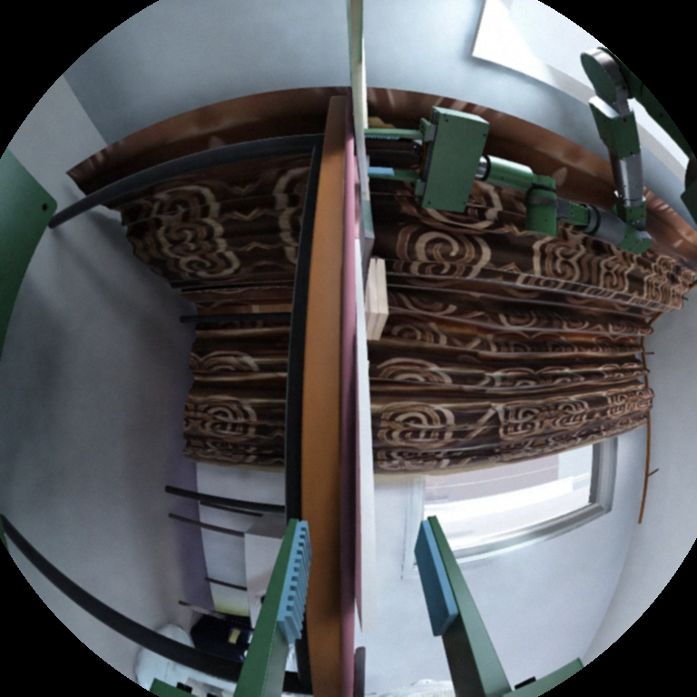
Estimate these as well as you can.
Query: Tell me the distance from the camera to the beige book at (371,328).
Result: 70.6 cm
Query: Along the viewing direction, how far away is pixel (71,458)?
Result: 38.1 cm
Query: Please tell me the depth of pixel (70,309) as seen from the camera.
Result: 41.5 cm
Query: Checking: how far is the beige book at (371,328) from pixel (422,196)?
Result: 39.5 cm
Query: Which object, pixel (422,196) or pixel (312,307), has more distance to the camera?
Result: pixel (422,196)
Query: From where the camera sits, does pixel (97,459) lie nearer than pixel (512,88)? Yes or no?
Result: no
Query: camera to pixel (490,176) distance pls
Result: 30.3 cm
Query: what's the real distance pixel (71,458) to pixel (97,459)
Result: 9.8 cm
